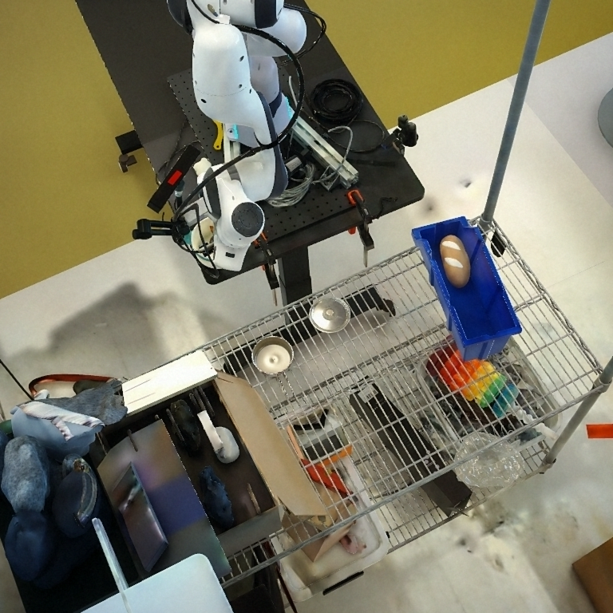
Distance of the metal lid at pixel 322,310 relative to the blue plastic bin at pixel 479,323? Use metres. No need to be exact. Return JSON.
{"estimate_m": 0.4}
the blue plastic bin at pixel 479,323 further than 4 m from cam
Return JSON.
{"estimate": false}
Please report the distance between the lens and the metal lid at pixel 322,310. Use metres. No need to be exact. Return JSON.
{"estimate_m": 2.1}
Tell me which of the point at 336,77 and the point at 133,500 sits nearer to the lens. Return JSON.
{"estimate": "point at 133,500"}
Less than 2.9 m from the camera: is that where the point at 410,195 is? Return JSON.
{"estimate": true}
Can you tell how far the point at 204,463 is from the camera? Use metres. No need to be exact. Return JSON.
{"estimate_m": 1.8}
